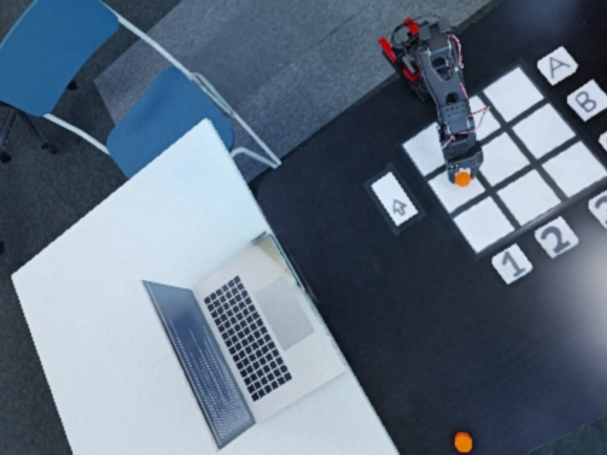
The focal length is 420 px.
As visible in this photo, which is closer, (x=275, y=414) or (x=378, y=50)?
(x=275, y=414)

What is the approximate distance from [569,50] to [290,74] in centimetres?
125.7

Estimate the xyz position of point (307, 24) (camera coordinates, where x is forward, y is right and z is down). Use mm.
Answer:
(1904, 20, -917)

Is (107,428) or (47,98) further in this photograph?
(47,98)

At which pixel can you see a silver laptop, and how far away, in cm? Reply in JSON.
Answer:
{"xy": [282, 347], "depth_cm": 95.9}

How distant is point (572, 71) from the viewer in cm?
84.2

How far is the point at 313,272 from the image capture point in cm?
98.2

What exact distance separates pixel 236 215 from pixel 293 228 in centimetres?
15.4

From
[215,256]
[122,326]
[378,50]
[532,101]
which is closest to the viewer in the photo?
[532,101]

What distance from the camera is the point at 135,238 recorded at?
1158mm

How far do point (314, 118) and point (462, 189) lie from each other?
1065 millimetres

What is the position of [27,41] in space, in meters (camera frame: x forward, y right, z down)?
(1.252, -0.806, -0.543)

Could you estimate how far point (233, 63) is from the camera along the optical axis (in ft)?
6.619

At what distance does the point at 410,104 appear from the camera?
3.122 feet

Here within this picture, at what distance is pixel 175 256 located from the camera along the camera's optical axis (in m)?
1.106

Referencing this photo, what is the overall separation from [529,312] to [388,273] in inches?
11.22

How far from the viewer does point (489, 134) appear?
88.3cm

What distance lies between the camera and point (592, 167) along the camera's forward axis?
81.0cm
